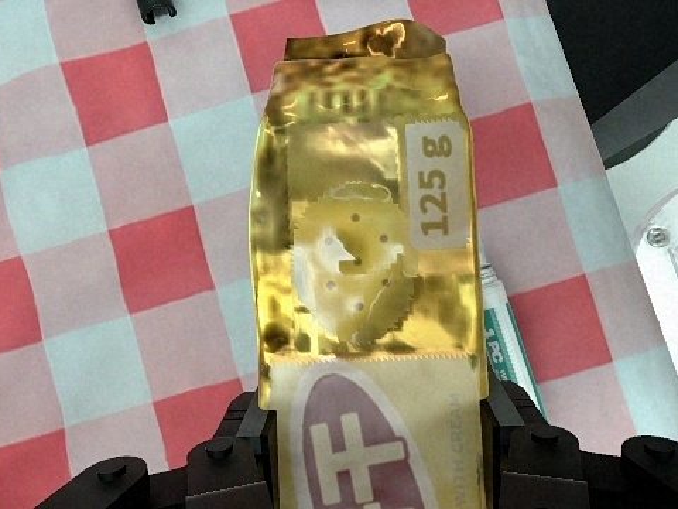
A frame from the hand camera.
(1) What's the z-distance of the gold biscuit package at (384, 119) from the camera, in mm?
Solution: 133 mm
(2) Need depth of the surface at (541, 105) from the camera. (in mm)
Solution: 264 mm
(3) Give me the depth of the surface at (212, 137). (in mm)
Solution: 271 mm
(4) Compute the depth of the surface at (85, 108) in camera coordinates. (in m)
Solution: 0.274 m
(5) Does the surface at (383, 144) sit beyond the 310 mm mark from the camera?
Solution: no
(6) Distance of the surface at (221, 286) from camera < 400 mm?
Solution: yes
